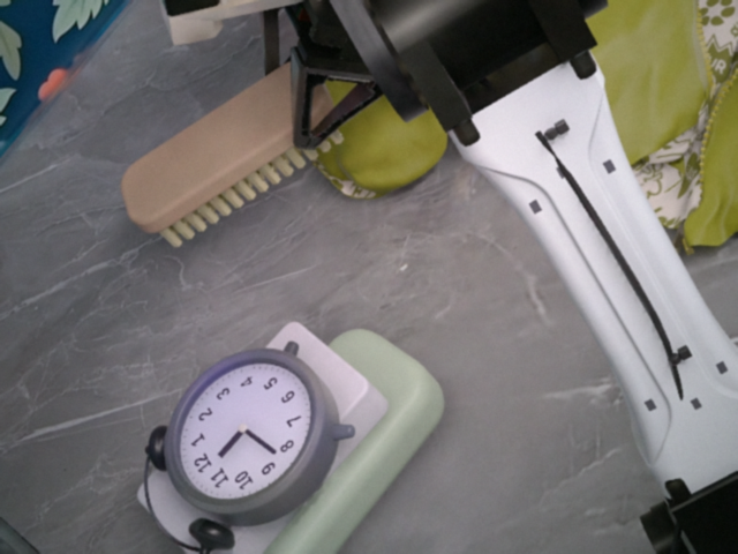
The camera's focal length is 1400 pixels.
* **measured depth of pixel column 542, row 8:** 519 millimeters.
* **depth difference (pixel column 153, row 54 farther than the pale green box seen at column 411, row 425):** 311 millimeters.
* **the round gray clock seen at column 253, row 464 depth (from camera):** 793 millimeters.
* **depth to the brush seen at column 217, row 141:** 889 millimeters.
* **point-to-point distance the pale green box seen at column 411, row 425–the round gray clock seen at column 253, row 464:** 105 millimeters.
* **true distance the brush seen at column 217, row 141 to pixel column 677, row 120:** 289 millimeters.
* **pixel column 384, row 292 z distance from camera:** 937 millimeters.
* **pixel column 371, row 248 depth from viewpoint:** 960 millimeters.
